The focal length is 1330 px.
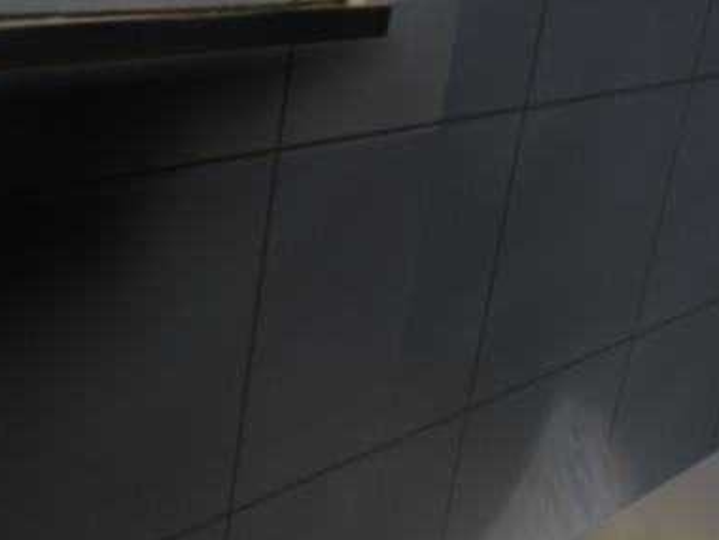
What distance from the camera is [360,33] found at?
1.336 m

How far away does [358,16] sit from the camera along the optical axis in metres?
1.324

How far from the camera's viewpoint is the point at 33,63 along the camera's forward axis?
1036 mm

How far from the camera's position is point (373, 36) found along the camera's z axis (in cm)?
135.4

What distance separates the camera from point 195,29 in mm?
1159

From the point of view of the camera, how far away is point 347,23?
4.314 feet

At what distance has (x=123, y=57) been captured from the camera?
1107mm

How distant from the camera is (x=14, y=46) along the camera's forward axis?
1.017 meters

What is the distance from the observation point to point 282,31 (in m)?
1.247
